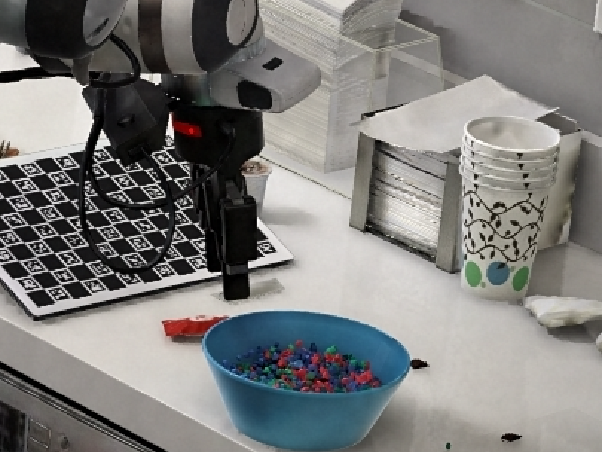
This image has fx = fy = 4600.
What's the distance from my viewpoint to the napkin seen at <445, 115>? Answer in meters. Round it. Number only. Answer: 4.3
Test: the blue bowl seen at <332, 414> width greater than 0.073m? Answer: yes
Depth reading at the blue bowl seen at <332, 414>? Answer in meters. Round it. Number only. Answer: 3.8
